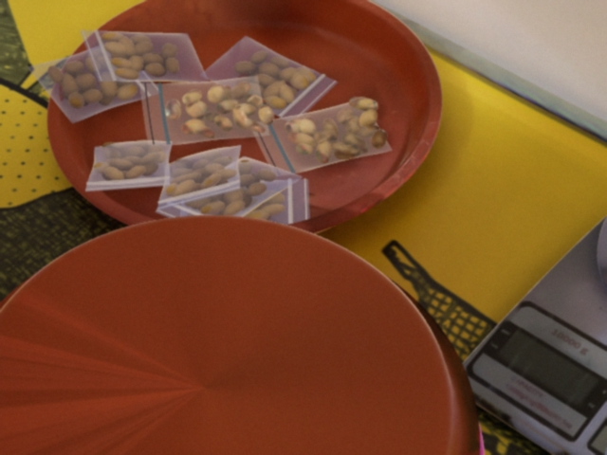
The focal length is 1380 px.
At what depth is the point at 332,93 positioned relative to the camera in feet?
3.030

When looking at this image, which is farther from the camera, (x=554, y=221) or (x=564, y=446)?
(x=554, y=221)

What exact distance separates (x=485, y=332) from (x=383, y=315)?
15.1 cm

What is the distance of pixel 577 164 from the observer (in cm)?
87.4

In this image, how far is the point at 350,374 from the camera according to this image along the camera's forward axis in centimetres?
62.5

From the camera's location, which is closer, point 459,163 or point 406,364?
point 406,364

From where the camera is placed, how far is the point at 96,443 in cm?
59.3

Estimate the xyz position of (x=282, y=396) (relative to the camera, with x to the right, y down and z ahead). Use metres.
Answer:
(-0.009, 0.075, 0.615)

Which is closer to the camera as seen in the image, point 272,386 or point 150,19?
point 272,386

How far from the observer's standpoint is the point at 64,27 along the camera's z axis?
3.235ft

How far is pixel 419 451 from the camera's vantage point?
59.9cm

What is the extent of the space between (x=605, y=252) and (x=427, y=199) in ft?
0.409

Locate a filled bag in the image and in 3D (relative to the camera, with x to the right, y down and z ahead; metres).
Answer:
(184, 175), at (-0.071, -0.031, 0.828)

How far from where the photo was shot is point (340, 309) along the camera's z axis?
2.136 feet

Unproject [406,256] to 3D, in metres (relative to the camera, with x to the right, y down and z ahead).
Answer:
(0.061, 0.017, 0.826)

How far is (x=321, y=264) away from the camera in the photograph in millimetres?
670

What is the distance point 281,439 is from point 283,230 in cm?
12.3

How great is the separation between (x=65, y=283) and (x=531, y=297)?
0.269 meters
